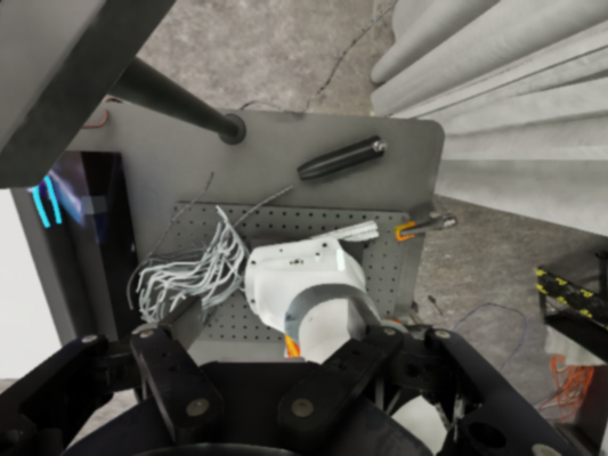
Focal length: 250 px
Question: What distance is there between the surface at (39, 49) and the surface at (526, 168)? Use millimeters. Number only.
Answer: 918

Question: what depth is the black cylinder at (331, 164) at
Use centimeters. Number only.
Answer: 43.3

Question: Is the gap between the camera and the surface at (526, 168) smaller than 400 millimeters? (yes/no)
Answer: no

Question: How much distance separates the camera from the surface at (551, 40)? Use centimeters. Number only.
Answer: 44.6

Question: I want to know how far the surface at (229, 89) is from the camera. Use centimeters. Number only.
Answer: 119.5

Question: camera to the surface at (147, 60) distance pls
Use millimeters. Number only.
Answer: 1150

